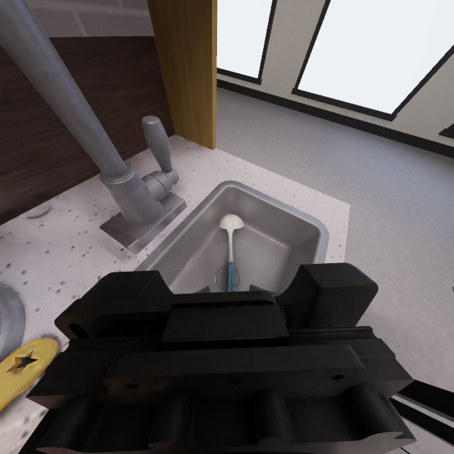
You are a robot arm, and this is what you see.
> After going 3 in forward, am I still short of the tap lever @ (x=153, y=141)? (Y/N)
N.
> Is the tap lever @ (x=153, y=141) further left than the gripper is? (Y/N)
Y.
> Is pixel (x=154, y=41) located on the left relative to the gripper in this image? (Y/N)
Y.
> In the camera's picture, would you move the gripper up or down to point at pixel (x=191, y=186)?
up
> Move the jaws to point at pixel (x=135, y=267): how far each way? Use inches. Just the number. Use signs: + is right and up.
(-4.2, +0.9)
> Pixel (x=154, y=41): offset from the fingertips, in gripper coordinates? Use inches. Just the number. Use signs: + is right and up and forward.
(-4.2, +11.5, +7.9)
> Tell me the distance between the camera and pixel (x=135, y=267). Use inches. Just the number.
6.0
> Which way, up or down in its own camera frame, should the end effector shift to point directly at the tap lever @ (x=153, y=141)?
up
